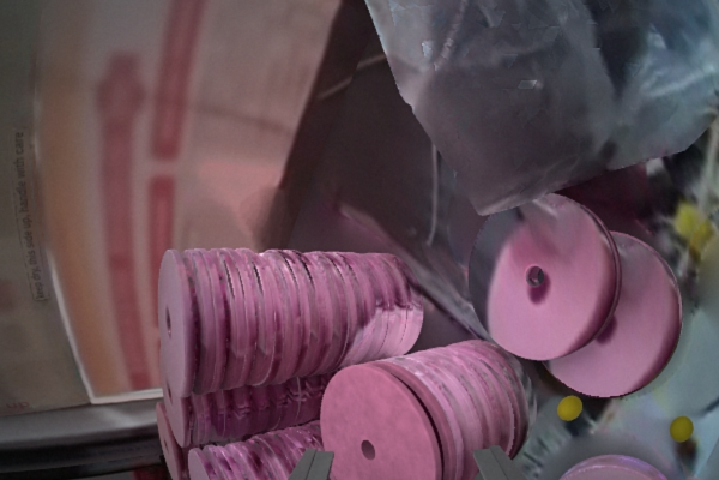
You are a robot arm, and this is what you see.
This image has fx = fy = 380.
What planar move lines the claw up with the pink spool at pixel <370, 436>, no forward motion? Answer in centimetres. 1.5 left / 0.8 up
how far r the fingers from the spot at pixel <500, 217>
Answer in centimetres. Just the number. 13.8
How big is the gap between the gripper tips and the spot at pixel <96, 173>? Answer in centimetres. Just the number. 34.0
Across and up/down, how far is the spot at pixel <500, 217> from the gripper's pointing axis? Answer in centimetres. 5.5 right / 11.7 up
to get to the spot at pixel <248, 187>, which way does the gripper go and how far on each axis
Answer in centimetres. 14.7 left / 17.2 up / 21.2 forward
